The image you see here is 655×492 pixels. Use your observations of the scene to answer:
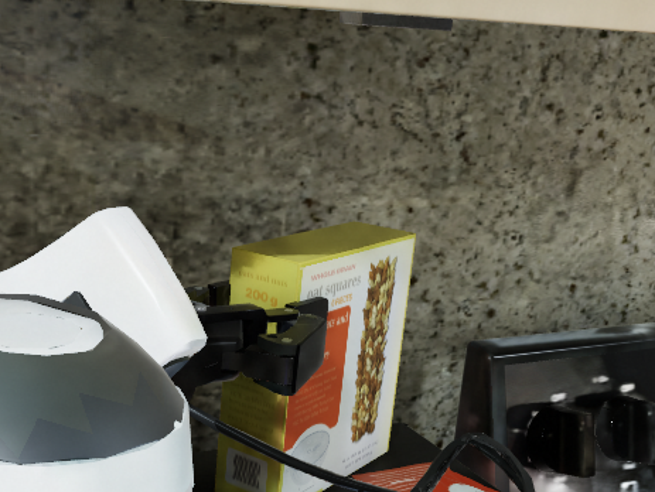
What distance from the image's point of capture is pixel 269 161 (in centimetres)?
68.6

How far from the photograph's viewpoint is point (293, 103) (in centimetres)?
68.5

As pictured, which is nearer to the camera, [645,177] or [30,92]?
[30,92]

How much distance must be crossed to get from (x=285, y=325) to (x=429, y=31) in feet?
1.033

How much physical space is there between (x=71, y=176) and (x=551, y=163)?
396 mm

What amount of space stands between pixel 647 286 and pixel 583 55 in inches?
9.08

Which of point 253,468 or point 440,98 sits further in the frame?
point 440,98

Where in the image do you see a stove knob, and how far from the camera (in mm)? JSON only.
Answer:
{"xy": [638, 429], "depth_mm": 756}

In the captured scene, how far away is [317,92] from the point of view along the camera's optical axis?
69.1cm

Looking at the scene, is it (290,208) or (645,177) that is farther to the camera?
(645,177)

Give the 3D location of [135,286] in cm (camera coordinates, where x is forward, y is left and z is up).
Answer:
(34.7, 7.0, -1.5)

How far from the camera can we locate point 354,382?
599 millimetres

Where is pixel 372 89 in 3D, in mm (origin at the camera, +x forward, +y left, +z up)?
(712, -32, 113)

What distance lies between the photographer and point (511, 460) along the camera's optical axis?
0.462 meters

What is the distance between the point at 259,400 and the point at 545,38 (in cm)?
39.5

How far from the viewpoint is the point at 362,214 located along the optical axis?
2.407 feet

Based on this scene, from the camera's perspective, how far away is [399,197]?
2.446 feet

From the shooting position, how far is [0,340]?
259mm
